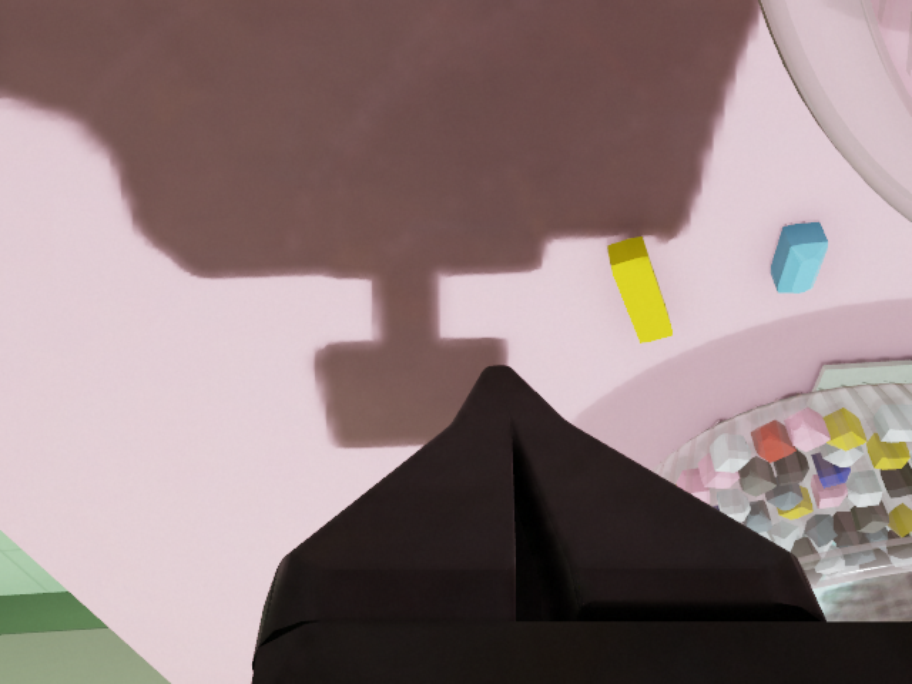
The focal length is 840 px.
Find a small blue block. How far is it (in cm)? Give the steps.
Position in the image: (810, 251)
Opposite edges: (799, 224), (799, 293)
Size in the image = 293 - 224 = 69 px
Actual size: about 1.5 cm
Depth = focal length * actual size / size in the image = 840 * 1.5 / 69 = 18.3 cm
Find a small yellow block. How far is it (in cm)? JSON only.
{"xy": [646, 285], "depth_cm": 17.7}
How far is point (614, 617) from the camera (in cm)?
6.4
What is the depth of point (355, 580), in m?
0.065
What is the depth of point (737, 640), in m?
0.061
